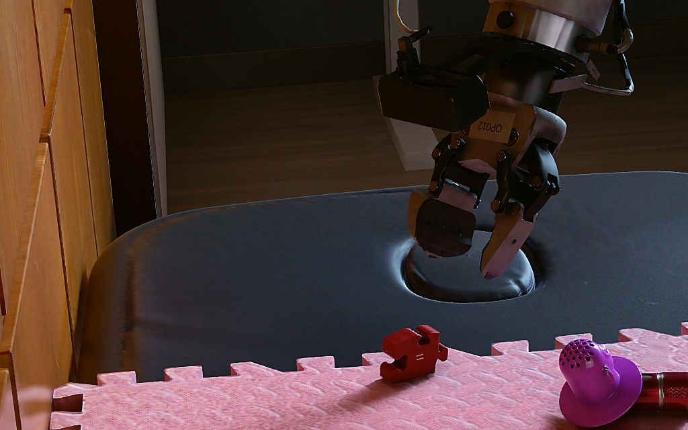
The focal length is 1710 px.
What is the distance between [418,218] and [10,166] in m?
0.290

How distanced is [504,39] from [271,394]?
0.288 m

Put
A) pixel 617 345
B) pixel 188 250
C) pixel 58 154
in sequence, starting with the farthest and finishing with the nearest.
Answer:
pixel 188 250, pixel 58 154, pixel 617 345

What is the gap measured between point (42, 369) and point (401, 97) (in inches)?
11.72

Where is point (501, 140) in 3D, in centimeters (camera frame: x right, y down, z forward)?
(10.7, -5.1, 115.8)

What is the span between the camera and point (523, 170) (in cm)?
117.6

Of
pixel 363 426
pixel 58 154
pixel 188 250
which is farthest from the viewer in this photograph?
pixel 188 250

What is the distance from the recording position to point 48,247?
1.239 meters

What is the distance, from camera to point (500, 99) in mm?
1162

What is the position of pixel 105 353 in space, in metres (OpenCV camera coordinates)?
(-0.183, 0.107, 1.314)

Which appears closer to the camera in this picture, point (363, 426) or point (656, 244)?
point (363, 426)

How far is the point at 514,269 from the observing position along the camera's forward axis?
141.7 centimetres

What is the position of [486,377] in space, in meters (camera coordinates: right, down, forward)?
(0.099, 0.112, 1.183)

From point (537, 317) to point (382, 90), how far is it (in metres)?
0.292

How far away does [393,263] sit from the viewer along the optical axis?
4.783ft

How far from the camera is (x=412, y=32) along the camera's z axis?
111.3cm

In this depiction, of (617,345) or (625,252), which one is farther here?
(625,252)

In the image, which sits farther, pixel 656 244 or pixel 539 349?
pixel 656 244

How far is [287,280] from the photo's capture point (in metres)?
1.422

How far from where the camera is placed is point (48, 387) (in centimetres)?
116.1

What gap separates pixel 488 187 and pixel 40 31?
0.491 m

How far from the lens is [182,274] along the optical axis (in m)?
1.457

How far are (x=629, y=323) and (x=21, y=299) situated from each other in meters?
0.488
